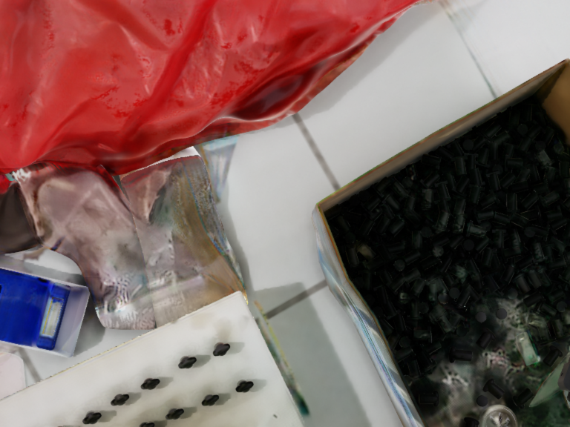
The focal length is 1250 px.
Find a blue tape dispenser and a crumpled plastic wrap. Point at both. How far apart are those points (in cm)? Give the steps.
Blue tape dispenser: pixel (43, 307), depth ~ 100.8 cm
Crumpled plastic wrap: pixel (105, 233), depth ~ 106.4 cm
Difference in the image plane ~ 7.2 cm
Depth difference = 106.4 - 100.8 = 5.6 cm
Straight-line distance = sqrt(difference in the image plane**2 + depth difference**2) = sqrt(7.2**2 + 5.6**2) = 9.1 cm
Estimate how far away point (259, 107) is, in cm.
101.3
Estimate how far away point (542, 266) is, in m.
1.106
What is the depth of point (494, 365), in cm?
109.8
